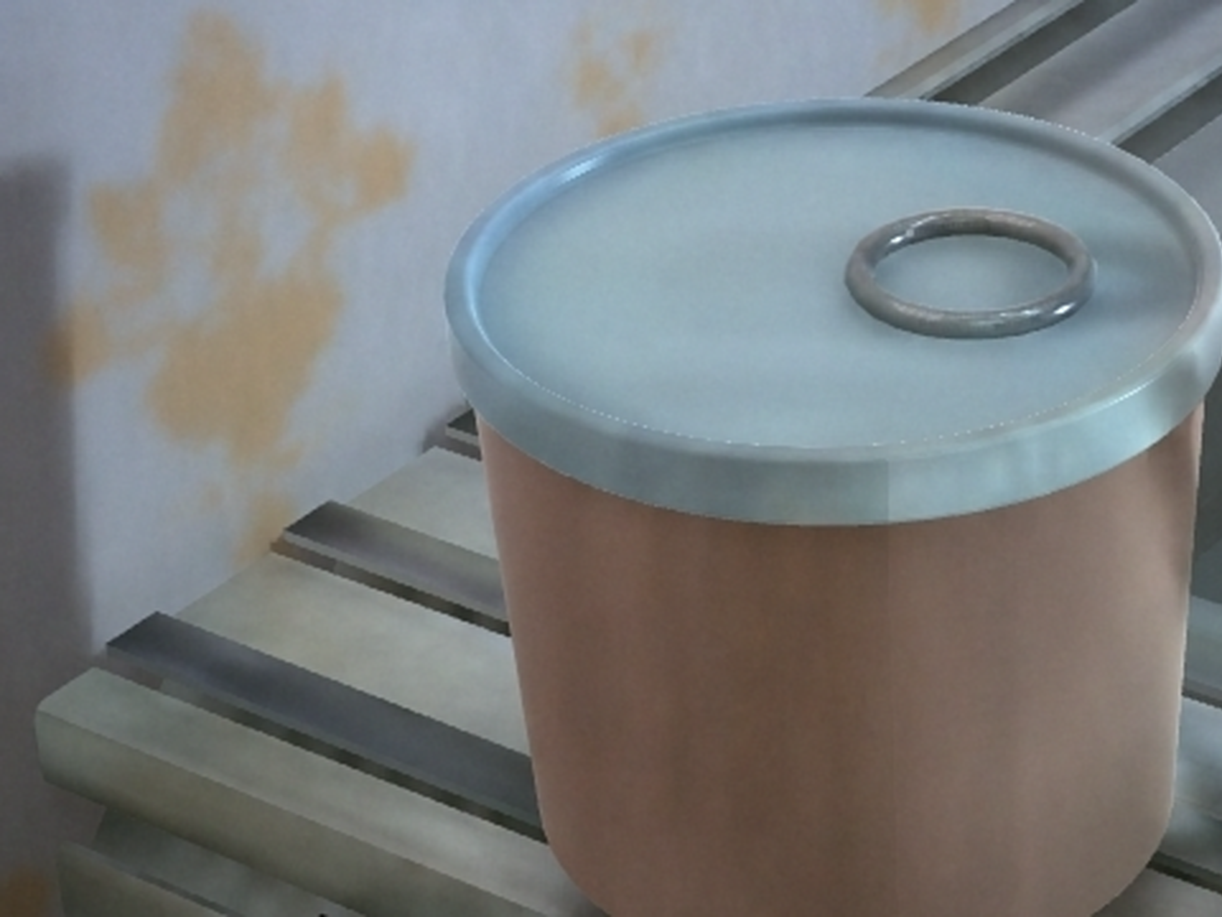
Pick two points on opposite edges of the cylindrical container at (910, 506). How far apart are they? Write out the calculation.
Actual size ≈ 6.6 cm
Edges: (488, 506), (1195, 506)
Size in the image = 1195 - 488 = 707 px
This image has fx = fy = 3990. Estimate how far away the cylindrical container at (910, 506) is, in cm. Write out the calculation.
Depth = focal length · actual size / size in the image = 3990 · 6.6 / 707 = 37.2 cm
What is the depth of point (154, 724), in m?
0.438
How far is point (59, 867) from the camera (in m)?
0.452
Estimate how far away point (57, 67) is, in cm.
41.9
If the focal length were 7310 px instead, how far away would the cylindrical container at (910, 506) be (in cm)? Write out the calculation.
Depth = focal length · actual size / size in the image = 7310 · 6.6 / 707 = 68.2 cm
